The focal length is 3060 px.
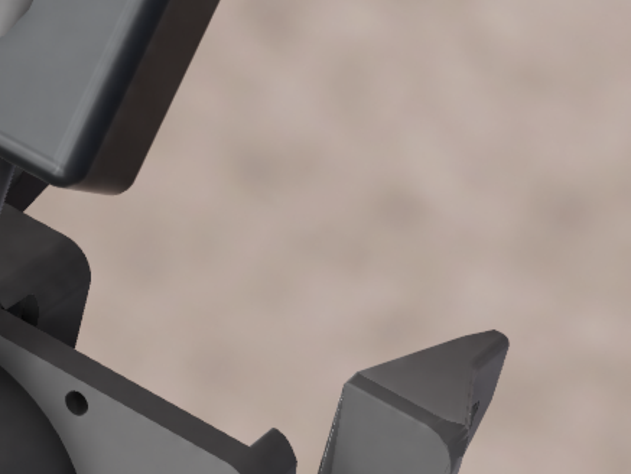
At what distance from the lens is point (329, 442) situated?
1.515 ft

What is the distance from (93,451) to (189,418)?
1.6 cm

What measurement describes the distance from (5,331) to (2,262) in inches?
0.64

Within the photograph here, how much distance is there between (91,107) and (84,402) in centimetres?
6.0

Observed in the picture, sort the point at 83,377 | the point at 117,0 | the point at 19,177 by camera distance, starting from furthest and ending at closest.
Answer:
the point at 19,177 → the point at 83,377 → the point at 117,0

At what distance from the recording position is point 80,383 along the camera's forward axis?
17.49 inches

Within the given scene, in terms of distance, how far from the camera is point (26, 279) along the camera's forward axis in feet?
1.51

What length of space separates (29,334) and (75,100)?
0.06 m

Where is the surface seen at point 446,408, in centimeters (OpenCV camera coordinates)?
(2.0, 2.6, 46.2)

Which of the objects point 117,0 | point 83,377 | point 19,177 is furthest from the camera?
point 19,177

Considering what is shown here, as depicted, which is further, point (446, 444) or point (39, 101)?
point (446, 444)

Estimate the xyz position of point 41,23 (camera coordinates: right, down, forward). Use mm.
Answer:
(-37, -28, 409)

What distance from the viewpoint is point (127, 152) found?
0.42 m

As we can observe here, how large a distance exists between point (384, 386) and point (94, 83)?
0.257 ft

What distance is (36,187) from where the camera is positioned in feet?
1.83

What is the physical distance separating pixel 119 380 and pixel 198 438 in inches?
0.63

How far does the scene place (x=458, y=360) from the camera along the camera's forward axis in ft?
1.62

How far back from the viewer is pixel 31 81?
40.9 centimetres

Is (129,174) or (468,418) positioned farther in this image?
(468,418)

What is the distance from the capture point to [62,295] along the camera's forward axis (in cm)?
46.6

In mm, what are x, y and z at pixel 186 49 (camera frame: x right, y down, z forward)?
(-18, -26, 419)

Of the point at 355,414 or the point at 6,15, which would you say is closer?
the point at 6,15

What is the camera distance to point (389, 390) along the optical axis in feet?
1.50
